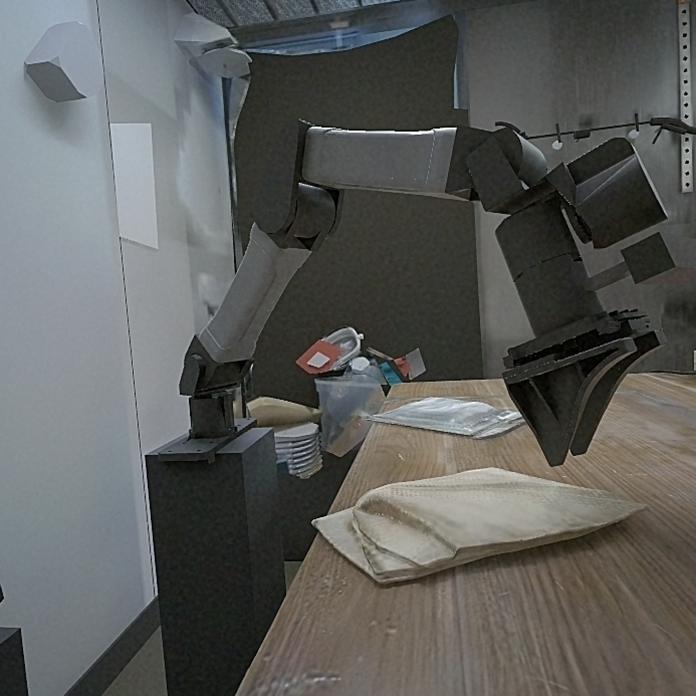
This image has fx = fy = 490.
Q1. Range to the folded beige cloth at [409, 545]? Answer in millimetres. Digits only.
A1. 331

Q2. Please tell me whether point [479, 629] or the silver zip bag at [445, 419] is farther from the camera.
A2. silver zip bag at [445, 419]

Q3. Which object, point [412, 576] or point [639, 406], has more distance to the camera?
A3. point [639, 406]

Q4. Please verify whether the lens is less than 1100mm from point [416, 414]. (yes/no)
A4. yes

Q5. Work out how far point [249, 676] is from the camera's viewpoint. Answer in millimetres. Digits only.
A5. 241

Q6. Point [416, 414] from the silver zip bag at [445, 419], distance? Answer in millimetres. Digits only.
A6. 57

